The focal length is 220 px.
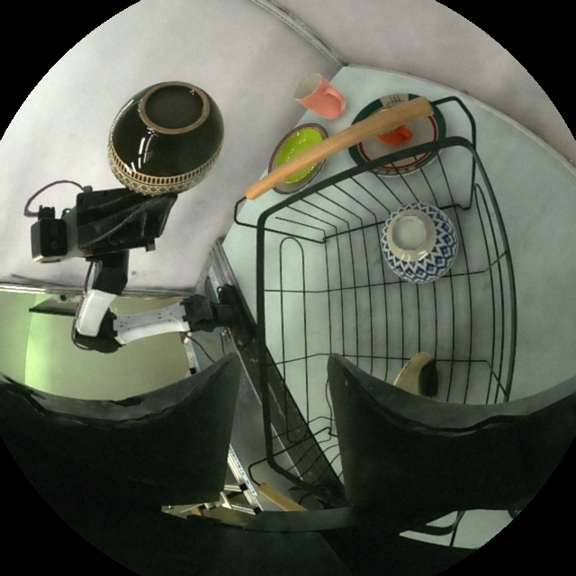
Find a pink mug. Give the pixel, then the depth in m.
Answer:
(320,103), 0.353 m

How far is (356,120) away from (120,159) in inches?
16.95

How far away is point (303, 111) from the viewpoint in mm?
518

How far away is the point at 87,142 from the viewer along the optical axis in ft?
0.982

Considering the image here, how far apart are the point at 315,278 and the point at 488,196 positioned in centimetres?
35.3

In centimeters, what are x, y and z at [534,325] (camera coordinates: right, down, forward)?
(33.2, 5.0, 16.4)

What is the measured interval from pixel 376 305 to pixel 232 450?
758 mm

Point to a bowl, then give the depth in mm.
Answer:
(163, 131), 107 mm

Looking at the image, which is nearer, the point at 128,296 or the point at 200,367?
the point at 128,296

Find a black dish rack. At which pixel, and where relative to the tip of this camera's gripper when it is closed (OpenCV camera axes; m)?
(346, 140), offset (0.057, -0.172, 0.062)

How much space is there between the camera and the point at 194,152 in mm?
135

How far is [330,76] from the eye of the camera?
1.445ft

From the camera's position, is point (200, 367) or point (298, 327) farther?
point (200, 367)

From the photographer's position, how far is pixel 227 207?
69.0cm

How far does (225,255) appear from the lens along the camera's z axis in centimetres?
72.5

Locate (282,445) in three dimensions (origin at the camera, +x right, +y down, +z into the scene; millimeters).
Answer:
(-16, 420, 494)

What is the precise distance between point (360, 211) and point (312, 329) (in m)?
0.250

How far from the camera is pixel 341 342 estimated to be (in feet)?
1.296

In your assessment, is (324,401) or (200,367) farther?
(200,367)

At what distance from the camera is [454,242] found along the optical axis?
0.227 metres
